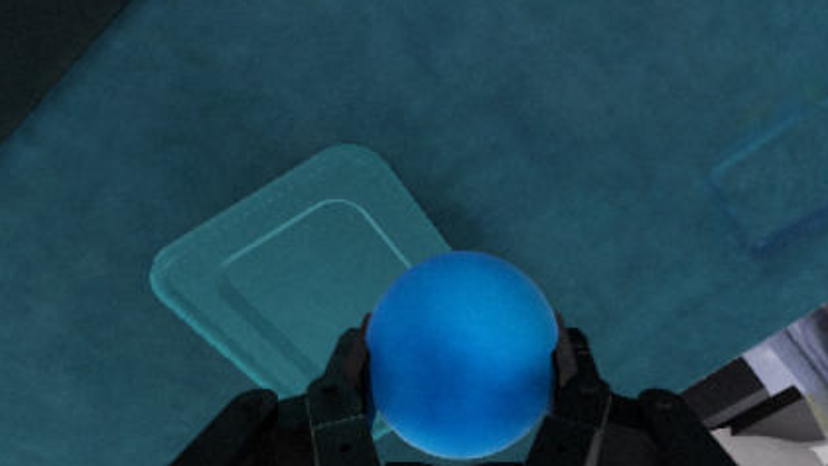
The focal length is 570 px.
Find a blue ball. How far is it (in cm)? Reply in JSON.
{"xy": [476, 393], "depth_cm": 15.4}
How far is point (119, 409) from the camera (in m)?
0.281
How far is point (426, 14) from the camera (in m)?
0.224
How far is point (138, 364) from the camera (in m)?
0.272
